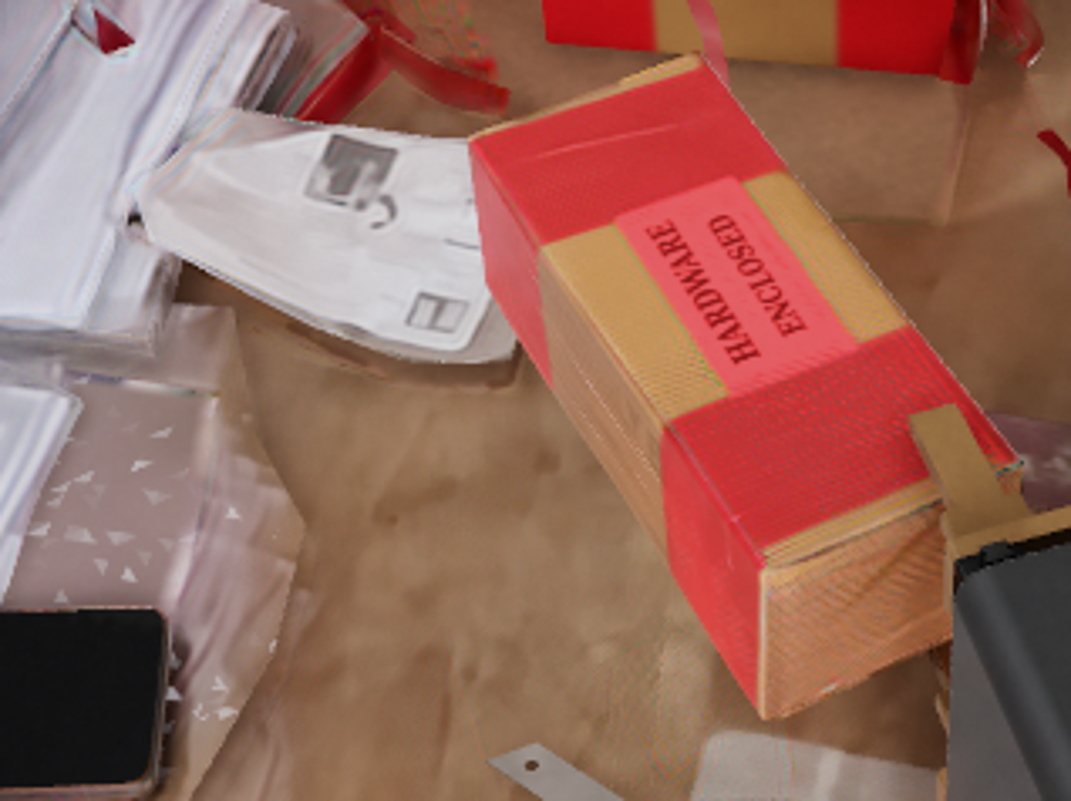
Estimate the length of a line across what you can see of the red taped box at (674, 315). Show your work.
True span ≈ 10.0 cm
Opposite edges: (552, 391), (831, 220)
Span in pixels = √((831 − 552)² + (391 − 220)²) = 327 px
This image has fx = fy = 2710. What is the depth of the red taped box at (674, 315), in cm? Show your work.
Distance = focal length × true span / span in pixels = 2710 × 10.0 / 327 = 82.9 cm
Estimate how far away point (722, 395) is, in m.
0.723
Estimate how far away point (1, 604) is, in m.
0.994
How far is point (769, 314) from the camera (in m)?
0.743
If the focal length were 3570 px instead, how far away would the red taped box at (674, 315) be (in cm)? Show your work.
Distance = focal length × true span / span in pixels = 3570 × 10.0 / 327 = 109.2 cm
